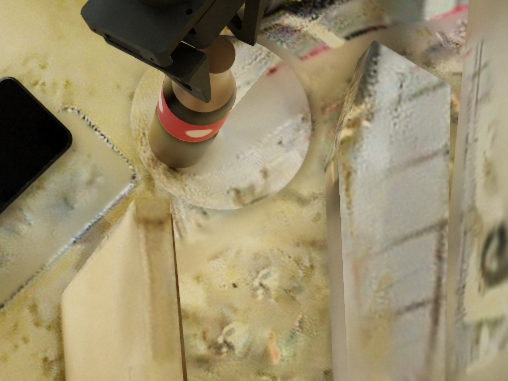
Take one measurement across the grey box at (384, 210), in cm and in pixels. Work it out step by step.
True size ≈ 9.5 cm
Edges: (326, 210), (448, 212)
Size in pixels = √((448 − 326)² + (212 − 210)²) = 122 px
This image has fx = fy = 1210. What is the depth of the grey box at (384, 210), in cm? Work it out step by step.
Depth = focal length × true size ÷ size in pixels = 1210 × 9.5 ÷ 122 = 94.2 cm
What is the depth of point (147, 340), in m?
0.75
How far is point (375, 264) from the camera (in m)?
0.92
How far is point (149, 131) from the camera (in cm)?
94.5
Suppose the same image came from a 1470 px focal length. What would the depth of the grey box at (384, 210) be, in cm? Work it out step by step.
Depth = focal length × true size ÷ size in pixels = 1470 × 9.5 ÷ 122 = 114.5 cm
